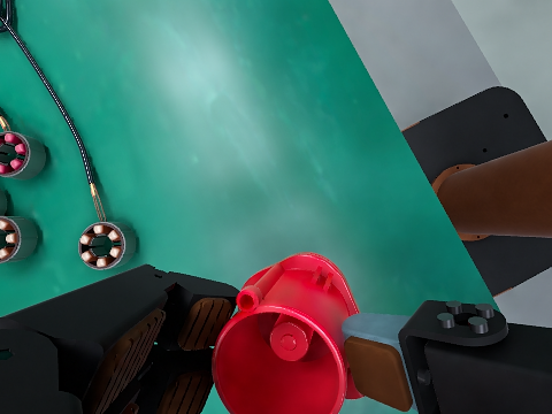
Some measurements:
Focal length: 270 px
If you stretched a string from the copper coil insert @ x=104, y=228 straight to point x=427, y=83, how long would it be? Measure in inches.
~43.8 in
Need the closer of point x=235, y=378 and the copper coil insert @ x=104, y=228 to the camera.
point x=235, y=378
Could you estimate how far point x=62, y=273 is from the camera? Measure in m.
~0.227 m
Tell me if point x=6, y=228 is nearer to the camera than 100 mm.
no
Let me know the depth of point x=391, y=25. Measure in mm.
~975 mm
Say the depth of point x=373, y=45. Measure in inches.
~38.4 in
